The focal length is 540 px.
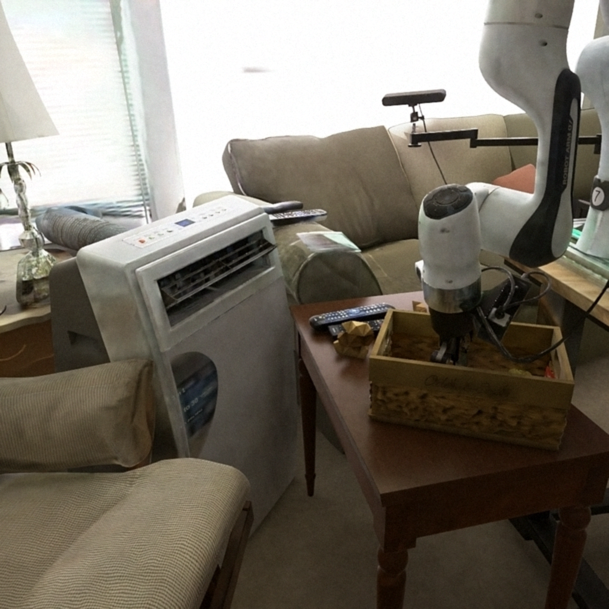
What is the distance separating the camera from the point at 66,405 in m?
0.94

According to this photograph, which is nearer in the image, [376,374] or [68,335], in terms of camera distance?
[376,374]

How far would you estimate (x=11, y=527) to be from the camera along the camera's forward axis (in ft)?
2.85

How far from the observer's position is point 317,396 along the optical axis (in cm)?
177.9

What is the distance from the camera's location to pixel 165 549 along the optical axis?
29.91 inches

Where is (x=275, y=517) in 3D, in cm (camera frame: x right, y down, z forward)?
(-8.0, 58.0, 146.4)

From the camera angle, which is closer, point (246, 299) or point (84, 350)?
point (84, 350)

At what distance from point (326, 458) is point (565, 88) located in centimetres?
127.6

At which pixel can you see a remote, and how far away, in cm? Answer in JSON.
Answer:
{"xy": [305, 216], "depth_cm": 155.2}

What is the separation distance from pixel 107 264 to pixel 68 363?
1.035 ft

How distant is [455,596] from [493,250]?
2.827 feet

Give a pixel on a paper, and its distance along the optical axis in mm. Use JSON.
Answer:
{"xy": [335, 251], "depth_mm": 1355}

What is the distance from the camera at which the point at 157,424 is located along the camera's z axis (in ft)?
3.45

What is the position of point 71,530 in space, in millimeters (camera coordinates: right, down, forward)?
(-373, 362, 860)

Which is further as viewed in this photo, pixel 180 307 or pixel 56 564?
pixel 180 307

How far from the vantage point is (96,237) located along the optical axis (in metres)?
1.72

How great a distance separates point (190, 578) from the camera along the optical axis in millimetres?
737

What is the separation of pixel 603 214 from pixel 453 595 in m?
0.89

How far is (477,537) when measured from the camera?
1.38 m
